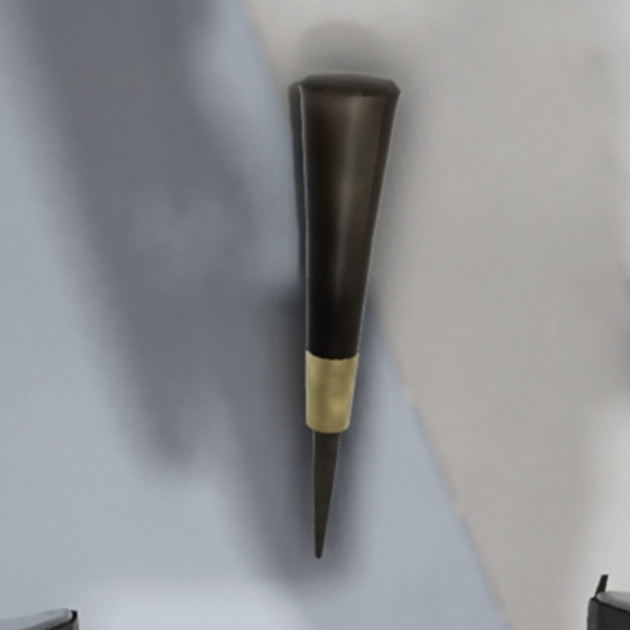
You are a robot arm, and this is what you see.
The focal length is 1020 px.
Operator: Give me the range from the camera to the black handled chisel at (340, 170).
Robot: Maybe 18.4 centimeters.
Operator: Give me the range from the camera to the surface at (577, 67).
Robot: Maybe 19.0 centimeters.
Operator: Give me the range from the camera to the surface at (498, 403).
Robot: Maybe 21.4 centimeters.
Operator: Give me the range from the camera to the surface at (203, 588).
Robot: Maybe 23.4 centimeters.
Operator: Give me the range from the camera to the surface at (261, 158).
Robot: Maybe 20.0 centimeters.
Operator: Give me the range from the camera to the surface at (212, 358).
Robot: Maybe 21.5 centimeters.
